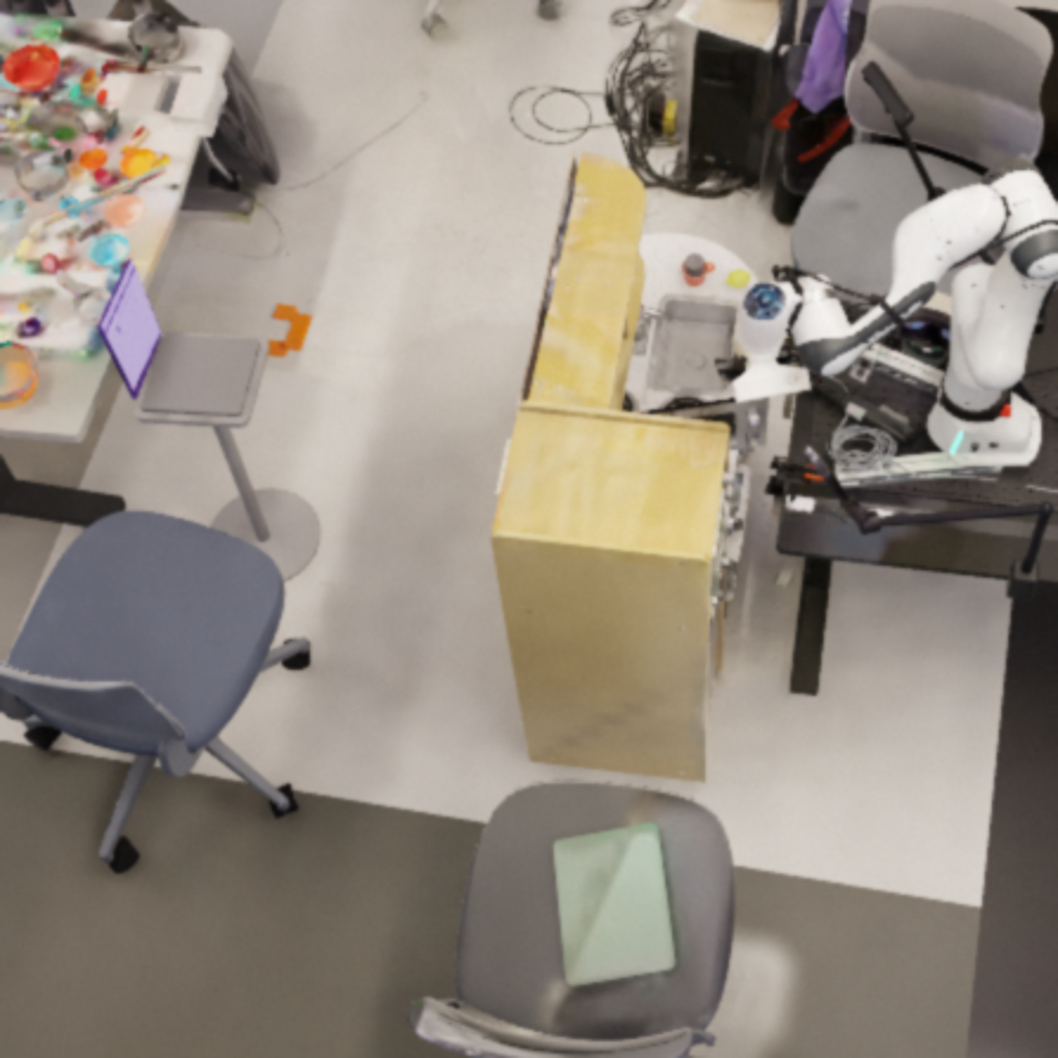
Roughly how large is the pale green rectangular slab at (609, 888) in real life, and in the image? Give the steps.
True span ~ 26.4 cm
Opposite edges: (602, 830), (621, 977)
Apparent span = sqrt((621 - 602)**2 + (977 - 830)**2) = 148 px
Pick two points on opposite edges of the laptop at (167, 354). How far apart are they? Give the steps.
True span ~ 32.0 cm
Opposite edges: (102, 312), (243, 402)
Apparent span = sqrt((243 - 102)**2 + (402 - 312)**2) = 167 px
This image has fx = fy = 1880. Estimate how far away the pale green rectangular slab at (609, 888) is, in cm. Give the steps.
Depth = focal length * true span / apparent span = 1880 * 26.4 / 148 = 335.4 cm
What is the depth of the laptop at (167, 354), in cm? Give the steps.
Depth = focal length * true span / apparent span = 1880 * 32.0 / 167 = 360.2 cm
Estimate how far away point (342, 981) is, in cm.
382.9
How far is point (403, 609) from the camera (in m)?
4.287
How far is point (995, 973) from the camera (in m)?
3.881
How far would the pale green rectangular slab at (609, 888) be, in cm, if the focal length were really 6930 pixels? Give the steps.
Depth = focal length * true span / apparent span = 6930 * 26.4 / 148 = 1236.2 cm
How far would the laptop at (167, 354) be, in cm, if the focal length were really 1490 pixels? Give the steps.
Depth = focal length * true span / apparent span = 1490 * 32.0 / 167 = 285.5 cm
